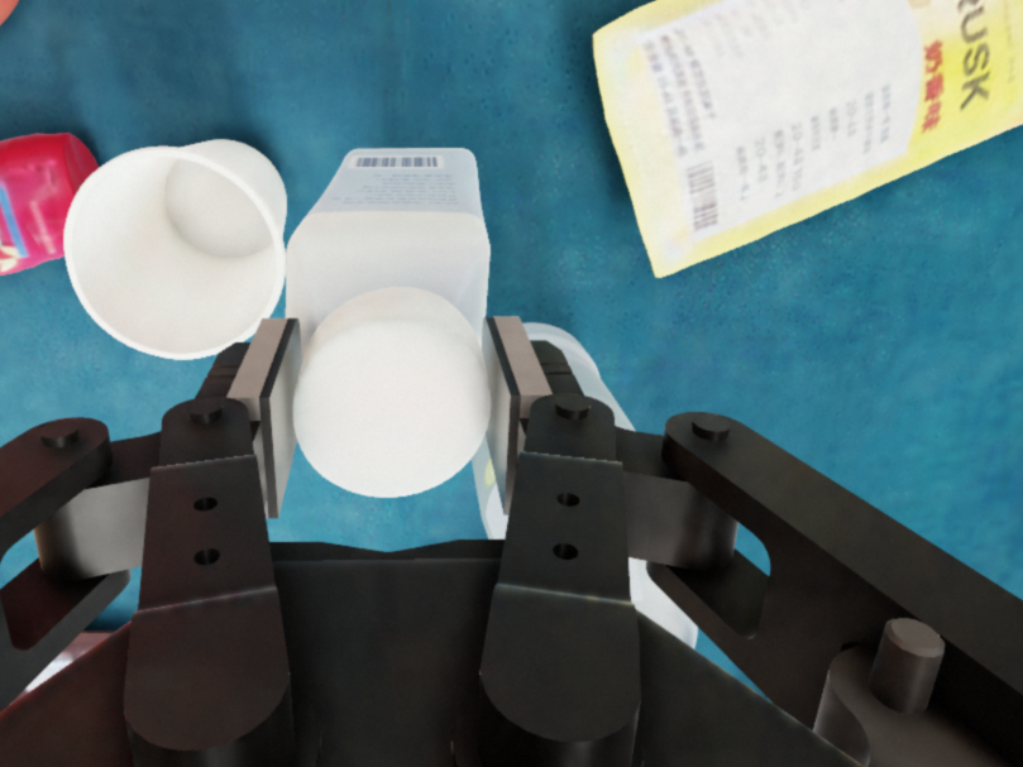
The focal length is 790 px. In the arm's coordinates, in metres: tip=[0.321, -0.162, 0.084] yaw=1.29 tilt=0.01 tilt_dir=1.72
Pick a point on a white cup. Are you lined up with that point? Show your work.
White cup: pixel (187, 268)
Going straight down, the gripper lands at: (390, 220)
Error right in the picture ≈ -0.083 m
Error up in the picture ≈ -0.032 m
Picture right, in the arm's axes = (cos(yaw), sin(yaw)) = (cos(1.29), sin(1.29)) = (0.277, 0.961)
Picture up, in the arm's axes = (-sin(yaw), cos(yaw)) = (-0.961, 0.277)
Move = error right × picture right + error up × picture up = -0.083 × (0.277, 0.961) + (-0.032) × (-0.961, 0.277) = (0.008, -0.089) m
Target = tip + move = (0.321, -0.162) + (0.008, -0.089) = (0.329, -0.251) m
Distance to move = √(0.008² + (-0.089)²) = 0.089 m
Lined up (within 0.02 m)? 0.089 ≥ 0.02, so no
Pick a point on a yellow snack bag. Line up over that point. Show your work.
Yellow snack bag: pixel (941, 47)
Going straight down, the gripper lands at: (390, 220)
Error right in the picture ≈ 0.201 m
Error up in the picture ≈ 0.053 m
Picture right, in the arm's axes = (cos(yaw), sin(yaw)) = (cos(1.29), sin(1.29)) = (0.277, 0.961)
Picture up, in the arm's axes = (-sin(yaw), cos(yaw)) = (-0.961, 0.277)
Move = error right × picture right + error up × picture up = 0.201 × (0.277, 0.961) + 0.053 × (-0.961, 0.277) = (0.005, 0.208) m
Target = tip + move = (0.321, -0.162) + (0.005, 0.208) = (0.326, 0.046) m
Distance to move = √(0.005² + 0.208²) = 0.208 m
Lined up before the move (within 0.02 m)? 0.208 ≥ 0.02, so no
